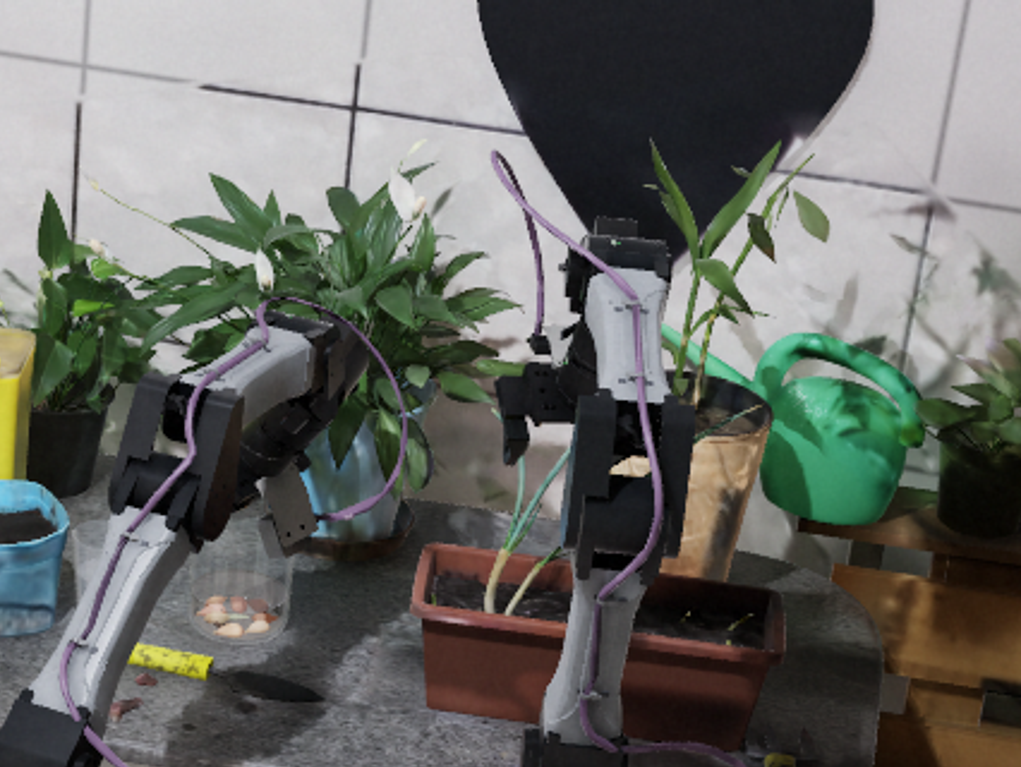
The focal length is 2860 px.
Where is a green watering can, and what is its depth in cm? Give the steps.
Pixel: (859, 435)
Edge pixels: (789, 333), (878, 519)
Size in the image = √((878 - 789)² + (519 - 333)²) = 206 px
Real size ≈ 22.5 cm
Depth = focal length × real size / size in the image = 2860 × 22.5 / 206 = 312.4 cm
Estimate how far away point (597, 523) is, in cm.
221.4
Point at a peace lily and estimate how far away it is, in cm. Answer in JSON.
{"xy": [353, 269], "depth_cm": 295.8}
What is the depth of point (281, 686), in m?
2.771
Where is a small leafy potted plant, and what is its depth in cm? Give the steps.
Pixel: (976, 447)
Edge pixels: (976, 359), (1015, 531)
Size in the image = √((1015 - 976)² + (531 - 359)²) = 176 px
Real size ≈ 19.2 cm
Depth = focal length × real size / size in the image = 2860 × 19.2 / 176 = 312.0 cm
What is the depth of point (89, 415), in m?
3.087
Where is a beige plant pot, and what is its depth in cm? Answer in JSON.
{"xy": [713, 530], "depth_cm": 294.8}
